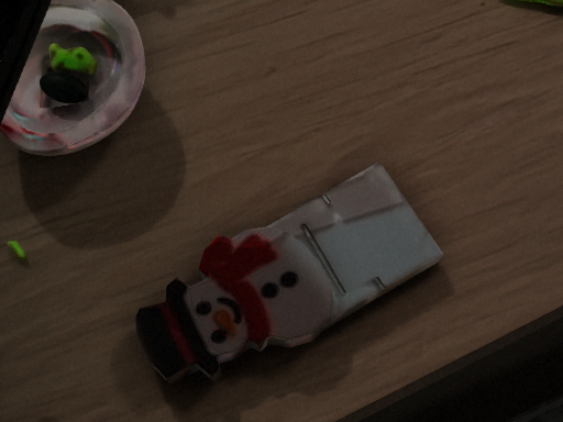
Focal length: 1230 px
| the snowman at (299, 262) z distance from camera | 0.32 m |
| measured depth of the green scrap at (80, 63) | 0.33 m |
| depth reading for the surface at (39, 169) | 0.34 m |
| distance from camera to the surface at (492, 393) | 1.06 m |
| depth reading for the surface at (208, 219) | 0.34 m |
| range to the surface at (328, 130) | 0.35 m |
